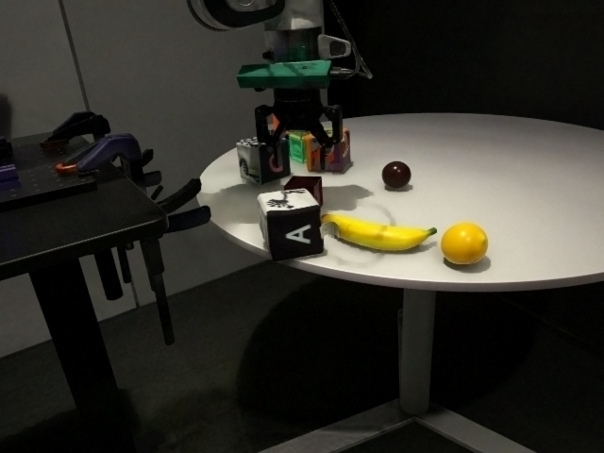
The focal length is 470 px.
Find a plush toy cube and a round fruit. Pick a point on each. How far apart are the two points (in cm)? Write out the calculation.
Plush toy cube: at (297, 225), depth ~ 65.5 cm
Round fruit: at (464, 236), depth ~ 60.4 cm
Offset across the image ~ 21.3 cm
Depth offset = 65.5 - 60.4 = 5.1 cm
Straight-line distance = sqrt(offset across the image**2 + depth offset**2) = sqrt(21.3**2 + 5.1**2) = 21.9 cm
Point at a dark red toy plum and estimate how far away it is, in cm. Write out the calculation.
Position in the image: (394, 179)
Edges: (383, 181), (409, 168)
Size in pixels = sqrt((409 - 383)**2 + (181 - 168)**2) = 29 px
Physical size ~ 5.3 cm
Depth = focal length * physical size / size in pixels = 470 * 5.3 / 29 = 85.9 cm
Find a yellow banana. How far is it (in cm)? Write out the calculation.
Position in the image: (387, 238)
Edges: (375, 248), (378, 224)
Size in pixels = sqrt((378 - 375)**2 + (248 - 224)**2) = 24 px
Physical size ~ 3.5 cm
Depth = focal length * physical size / size in pixels = 470 * 3.5 / 24 = 68.5 cm
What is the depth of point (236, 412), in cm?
138.6
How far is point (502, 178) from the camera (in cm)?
91.6
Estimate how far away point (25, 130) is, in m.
1.491
